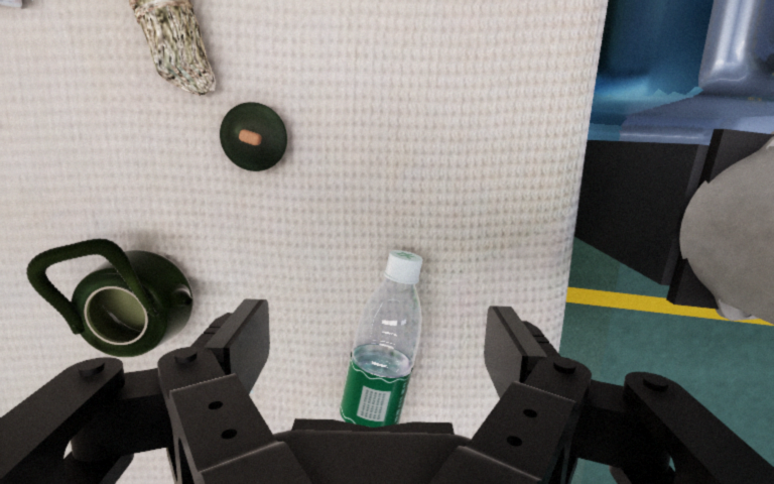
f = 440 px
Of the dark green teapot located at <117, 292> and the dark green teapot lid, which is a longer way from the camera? the dark green teapot
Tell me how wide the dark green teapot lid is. around 6.1 cm
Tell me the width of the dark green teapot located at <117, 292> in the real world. around 11.4 cm
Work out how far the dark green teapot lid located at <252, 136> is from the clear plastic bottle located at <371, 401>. around 26.1 cm
